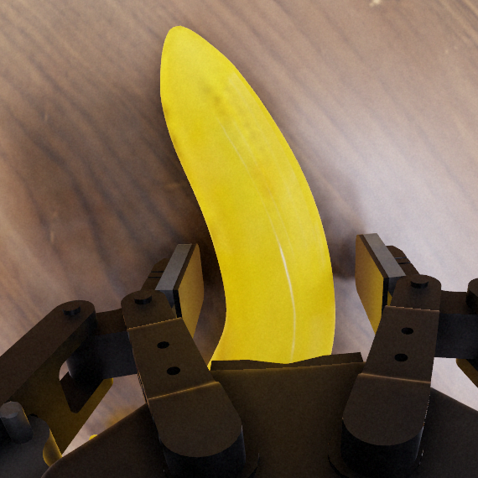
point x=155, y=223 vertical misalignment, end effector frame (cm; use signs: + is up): 1.2
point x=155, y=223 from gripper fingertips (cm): 4.8
